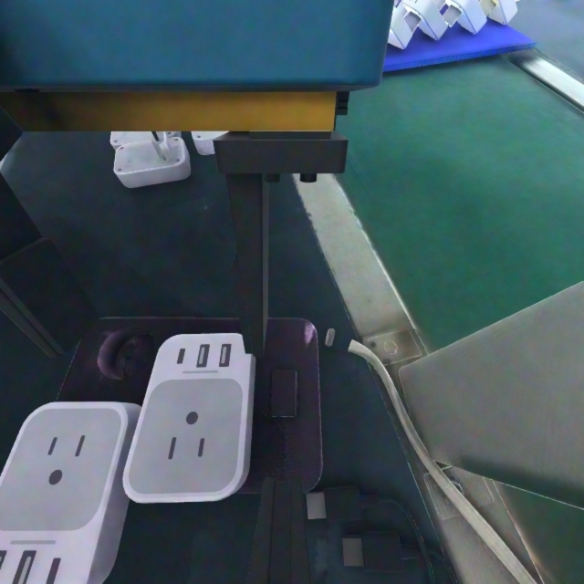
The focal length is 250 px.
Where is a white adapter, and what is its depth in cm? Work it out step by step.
Pixel: (215, 423)
Endpoints: (139, 415), (252, 421)
Size in pixels = sqrt((252 - 139)^2 + (421 - 415)^2) = 113 px
True size: about 6.1 cm
Distance = focal length * true size / size in pixels = 250 * 6.1 / 113 = 13.5 cm
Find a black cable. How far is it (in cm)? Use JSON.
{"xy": [351, 501], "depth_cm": 16.4}
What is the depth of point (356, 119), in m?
0.386
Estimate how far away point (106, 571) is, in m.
0.120
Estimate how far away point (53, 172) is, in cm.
32.6
